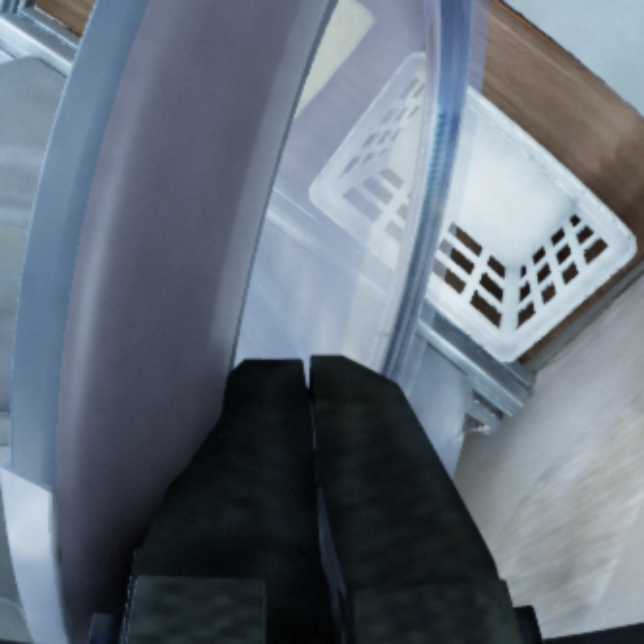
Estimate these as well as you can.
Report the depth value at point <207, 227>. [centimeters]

roughly 5.5 cm

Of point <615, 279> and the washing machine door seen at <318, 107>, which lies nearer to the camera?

the washing machine door seen at <318, 107>

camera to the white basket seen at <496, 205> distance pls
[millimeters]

roughly 363 mm

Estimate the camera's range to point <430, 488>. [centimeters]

roughly 6.1 cm

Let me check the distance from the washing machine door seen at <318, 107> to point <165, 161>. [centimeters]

roughly 4.1 cm

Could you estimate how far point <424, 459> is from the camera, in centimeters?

roughly 6.4 cm

